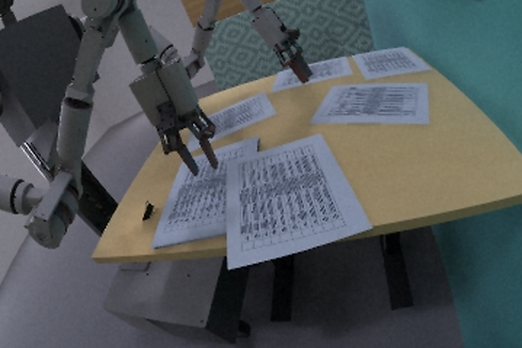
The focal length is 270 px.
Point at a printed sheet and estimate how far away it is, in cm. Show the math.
Location: (300, 194)
Edges: (227, 217), (347, 181)
Size in pixels = √((347 − 227)² + (217 − 181)²) = 125 px
True size ≈ 21.4 cm
Depth = focal length × true size ÷ size in pixels = 270 × 21.4 ÷ 125 = 46.2 cm
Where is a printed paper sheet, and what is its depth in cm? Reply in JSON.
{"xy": [183, 214], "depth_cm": 50.4}
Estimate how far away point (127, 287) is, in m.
0.904
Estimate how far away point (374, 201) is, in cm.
40.1
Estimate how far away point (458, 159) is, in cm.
40.1
